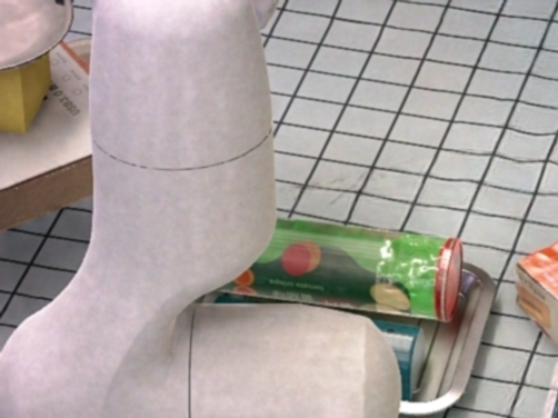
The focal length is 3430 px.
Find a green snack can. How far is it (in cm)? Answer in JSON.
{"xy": [286, 265], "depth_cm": 270.1}
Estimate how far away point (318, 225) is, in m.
2.717
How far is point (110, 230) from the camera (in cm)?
207.2
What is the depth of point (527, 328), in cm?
271.8
